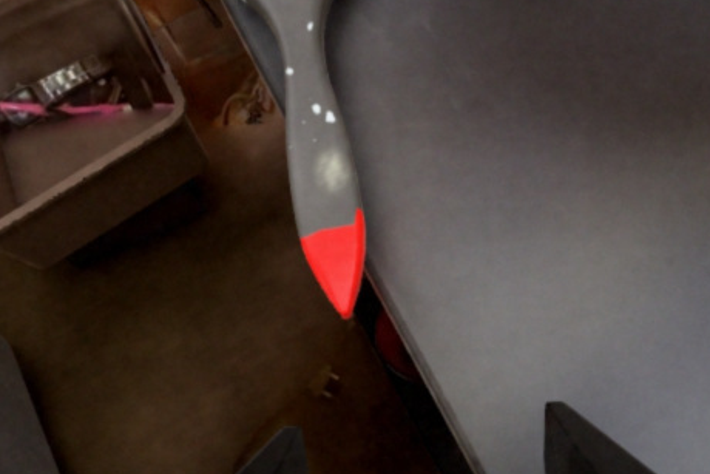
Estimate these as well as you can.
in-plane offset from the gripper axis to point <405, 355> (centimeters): 0.6 to the right, 23.8 down
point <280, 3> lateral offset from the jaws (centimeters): 4.0 to the left
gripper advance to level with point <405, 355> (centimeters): 36.5
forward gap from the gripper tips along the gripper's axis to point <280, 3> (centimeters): 12.0
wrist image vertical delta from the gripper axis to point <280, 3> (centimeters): 5.9 up
